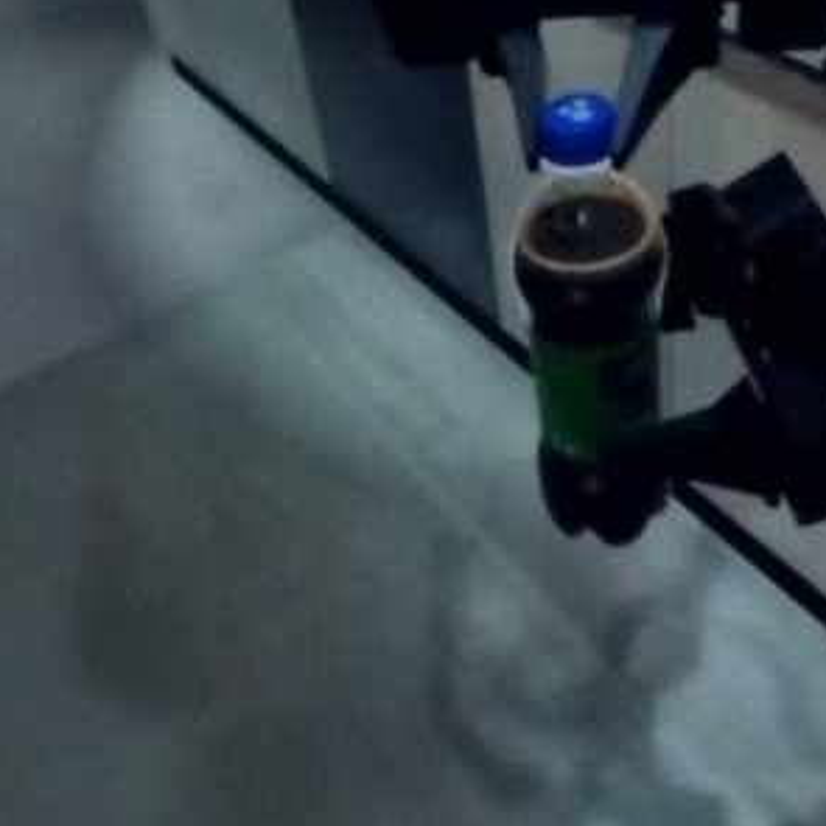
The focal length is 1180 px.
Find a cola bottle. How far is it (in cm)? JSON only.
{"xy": [586, 340], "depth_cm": 50.2}
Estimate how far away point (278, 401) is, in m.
2.068
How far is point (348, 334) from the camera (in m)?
2.173
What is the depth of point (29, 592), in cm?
183.5
